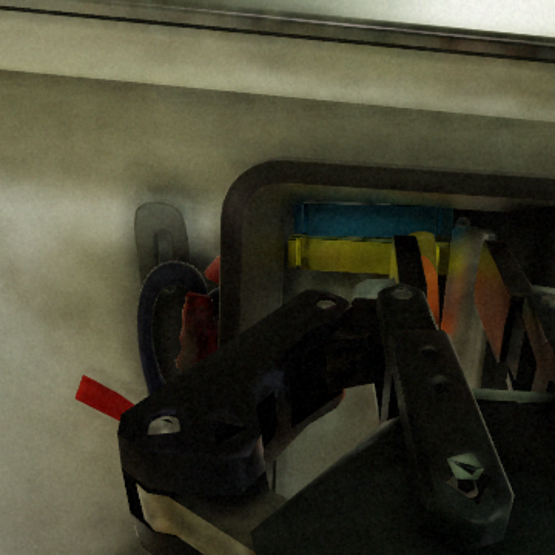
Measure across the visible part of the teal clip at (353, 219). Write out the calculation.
Real span ≈ 6.1 cm
Edges: (294, 219), (452, 219)
Span in pixels = 452 - 294 = 158 px
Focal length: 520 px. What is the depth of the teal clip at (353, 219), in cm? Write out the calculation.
Distance = focal length · real span / span in pixels = 520 · 6.1 / 158 = 20.1 cm
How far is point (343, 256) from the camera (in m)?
0.21
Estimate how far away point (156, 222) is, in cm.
20.9
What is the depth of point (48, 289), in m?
0.23
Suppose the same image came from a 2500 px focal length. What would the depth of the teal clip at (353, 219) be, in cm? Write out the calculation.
Distance = focal length · real span / span in pixels = 2500 · 6.1 / 158 = 96.5 cm
